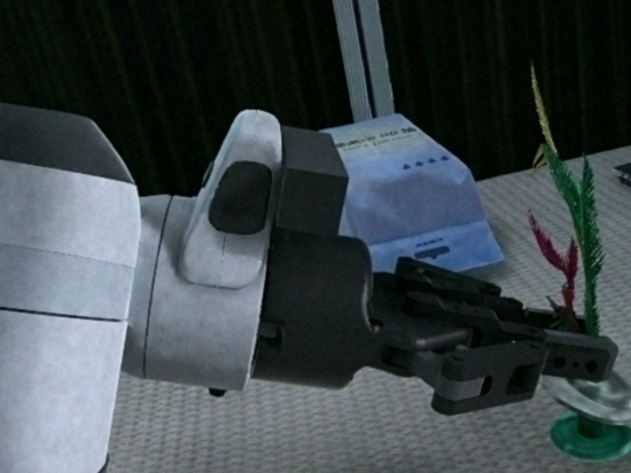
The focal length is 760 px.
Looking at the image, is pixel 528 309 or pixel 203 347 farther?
pixel 528 309

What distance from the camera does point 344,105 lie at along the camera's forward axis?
1029mm

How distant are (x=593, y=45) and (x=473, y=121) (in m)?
0.179

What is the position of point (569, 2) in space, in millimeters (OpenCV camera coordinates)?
(324, -298, 988)

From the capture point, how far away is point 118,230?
25.2cm

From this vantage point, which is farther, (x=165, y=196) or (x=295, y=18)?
(x=295, y=18)

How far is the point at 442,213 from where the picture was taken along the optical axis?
65.0cm

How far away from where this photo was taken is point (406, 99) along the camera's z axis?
3.394 ft

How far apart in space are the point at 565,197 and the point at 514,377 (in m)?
0.092

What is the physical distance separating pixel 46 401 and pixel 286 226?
118mm

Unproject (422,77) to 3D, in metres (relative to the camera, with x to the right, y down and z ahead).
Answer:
(0.143, -0.212, 1.023)

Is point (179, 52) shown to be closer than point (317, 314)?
No

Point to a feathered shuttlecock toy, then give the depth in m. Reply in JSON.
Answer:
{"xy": [591, 407], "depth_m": 0.365}

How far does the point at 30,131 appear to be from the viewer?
0.776ft

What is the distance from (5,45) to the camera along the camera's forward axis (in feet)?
3.105

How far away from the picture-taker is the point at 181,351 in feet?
1.057

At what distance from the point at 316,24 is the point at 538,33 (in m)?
0.289

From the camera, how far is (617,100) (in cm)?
103.8
